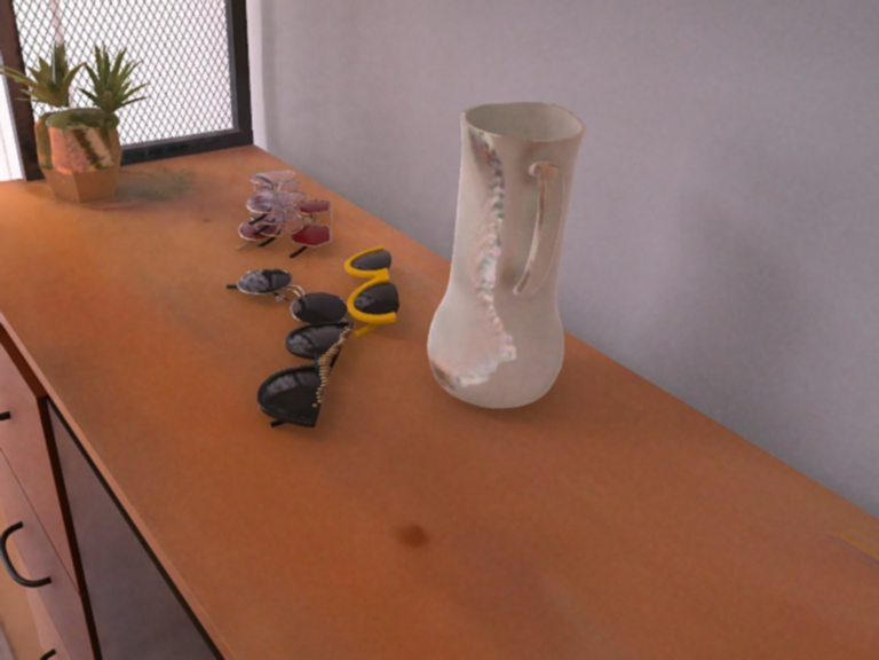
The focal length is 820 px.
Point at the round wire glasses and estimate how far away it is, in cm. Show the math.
Location: (275, 199)
Endpoints: (246, 200), (290, 192)
Size in pixels = √((290 − 246)² + (200 − 192)²) = 45 px
Actual size ≈ 4.5 cm
Depth = focal length × actual size / size in pixels = 820 × 4.5 / 45 = 82.0 cm
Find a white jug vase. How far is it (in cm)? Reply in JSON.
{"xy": [528, 191], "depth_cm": 53.3}
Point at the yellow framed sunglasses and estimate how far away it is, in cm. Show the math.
Location: (375, 304)
Endpoints: (350, 294), (395, 286)
Size in pixels = √((395 − 350)² + (294 − 286)²) = 46 px
Actual size ≈ 4.1 cm
Depth = focal length × actual size / size in pixels = 820 × 4.1 / 46 = 73.1 cm
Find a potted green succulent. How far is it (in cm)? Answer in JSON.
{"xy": [93, 167], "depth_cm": 88.1}
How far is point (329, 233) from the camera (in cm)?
84.5
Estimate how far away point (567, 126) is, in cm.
57.4
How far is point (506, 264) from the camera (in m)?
0.560
